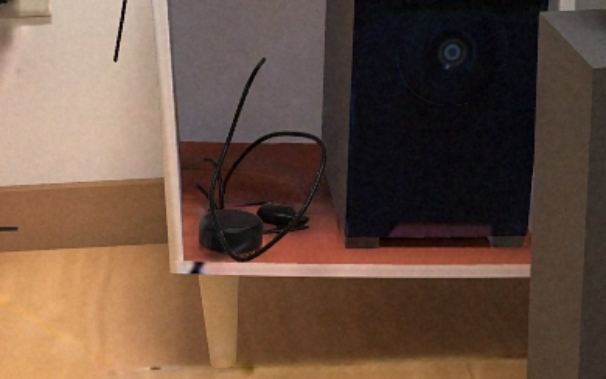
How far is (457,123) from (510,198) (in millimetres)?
80

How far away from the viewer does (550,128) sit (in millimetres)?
903

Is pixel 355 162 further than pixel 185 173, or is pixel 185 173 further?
pixel 185 173

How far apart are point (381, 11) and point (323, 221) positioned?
0.21 m

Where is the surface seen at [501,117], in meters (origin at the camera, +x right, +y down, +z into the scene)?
(0.159, -0.058, 1.144)

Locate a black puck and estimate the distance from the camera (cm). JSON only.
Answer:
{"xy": [230, 227], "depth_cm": 114.3}

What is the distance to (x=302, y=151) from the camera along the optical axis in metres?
1.41

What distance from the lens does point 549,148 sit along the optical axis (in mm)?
910

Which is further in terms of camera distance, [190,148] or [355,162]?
[190,148]

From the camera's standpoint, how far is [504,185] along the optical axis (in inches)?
45.82

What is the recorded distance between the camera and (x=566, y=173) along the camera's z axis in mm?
866

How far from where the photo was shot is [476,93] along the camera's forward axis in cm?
113.2

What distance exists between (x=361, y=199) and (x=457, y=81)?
0.405 ft

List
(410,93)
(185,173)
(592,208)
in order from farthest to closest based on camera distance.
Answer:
(185,173)
(410,93)
(592,208)

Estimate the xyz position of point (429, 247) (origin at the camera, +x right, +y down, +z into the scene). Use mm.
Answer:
(106, 49, 1182)

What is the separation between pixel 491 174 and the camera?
3.804 ft

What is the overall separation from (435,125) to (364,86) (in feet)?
0.22

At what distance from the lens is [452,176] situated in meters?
1.16
